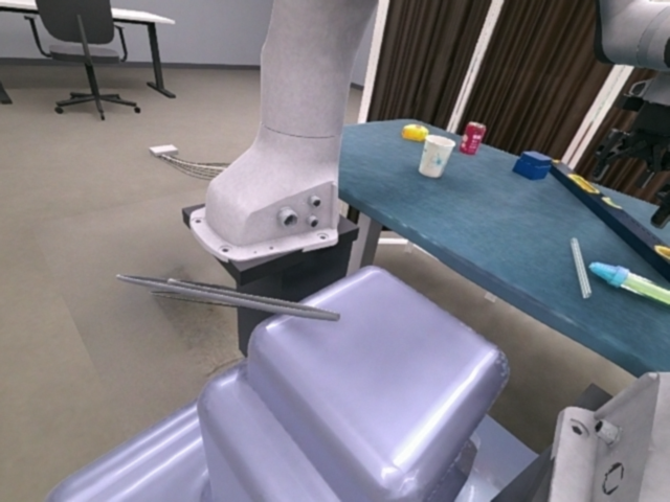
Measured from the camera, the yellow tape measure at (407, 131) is 1.022 m away.
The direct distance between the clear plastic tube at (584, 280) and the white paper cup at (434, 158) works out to 0.397 m.
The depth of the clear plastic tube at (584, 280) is 0.500 m.
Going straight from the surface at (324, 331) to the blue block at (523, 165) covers 0.818 m.
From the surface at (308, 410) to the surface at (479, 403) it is 0.152 m.
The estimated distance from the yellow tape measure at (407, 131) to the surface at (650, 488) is 0.972 m.
